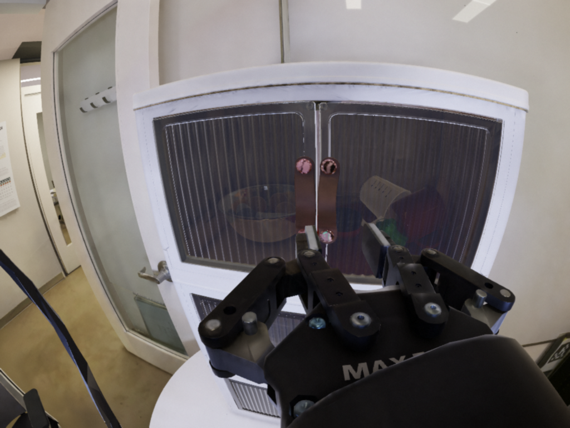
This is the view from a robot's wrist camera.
The depth of point column 151, row 278 is 79.5 centimetres.
For point column 124, row 382 versus point column 131, row 5, closer to the camera is point column 131, row 5.
The distance between the camera and point column 465, row 106 comes out to 17.7 centimetres.
The distance from the camera to point column 367, row 77 is 19.0 centimetres.
From where the picture was taken, point column 121, row 91 is about 60.7 centimetres away.
